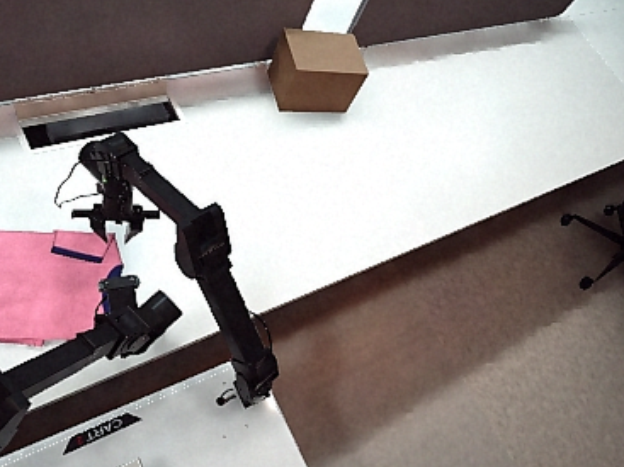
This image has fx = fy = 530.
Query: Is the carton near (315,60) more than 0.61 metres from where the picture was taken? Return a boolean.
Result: True
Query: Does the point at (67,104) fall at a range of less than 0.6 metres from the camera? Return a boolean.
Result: False
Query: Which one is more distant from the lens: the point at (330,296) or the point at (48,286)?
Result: The point at (330,296)
